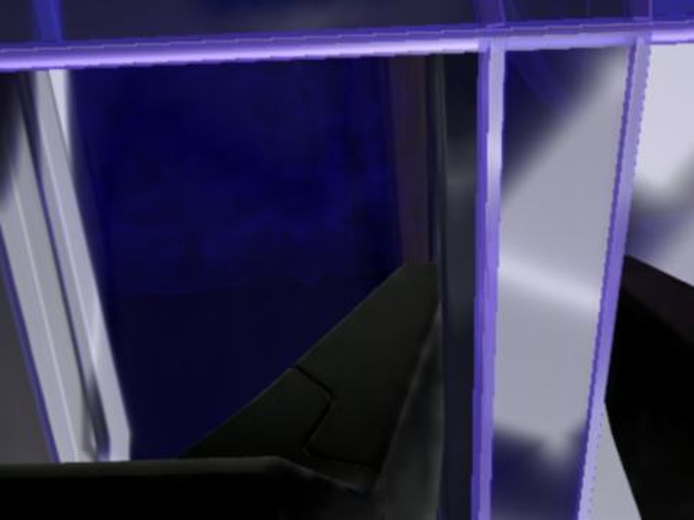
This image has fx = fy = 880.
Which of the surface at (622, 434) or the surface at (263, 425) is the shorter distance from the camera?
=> surface at (263, 425)
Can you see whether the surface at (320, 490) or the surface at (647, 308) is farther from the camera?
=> surface at (647, 308)
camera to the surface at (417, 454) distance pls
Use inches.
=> 3.0
